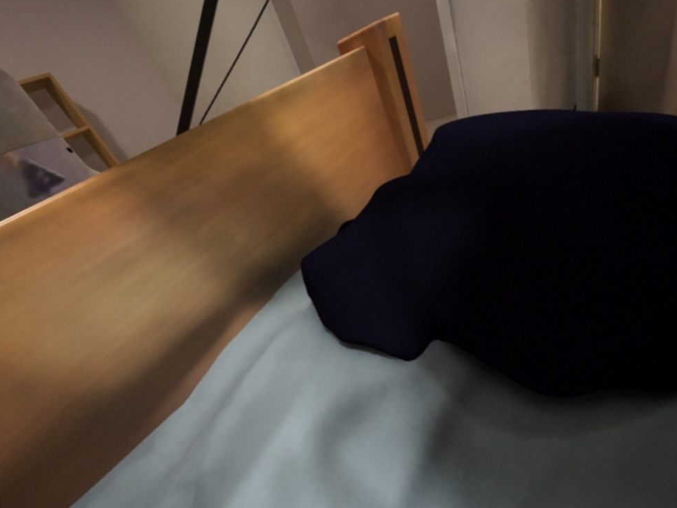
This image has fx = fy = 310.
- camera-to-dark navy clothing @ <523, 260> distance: 6.0 in
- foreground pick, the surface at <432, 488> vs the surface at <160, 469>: The surface at <432, 488>
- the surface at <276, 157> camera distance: 11.8 in
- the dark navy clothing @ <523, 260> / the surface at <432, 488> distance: 4.3 in
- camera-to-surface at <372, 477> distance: 5.7 in
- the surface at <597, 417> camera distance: 5.1 in
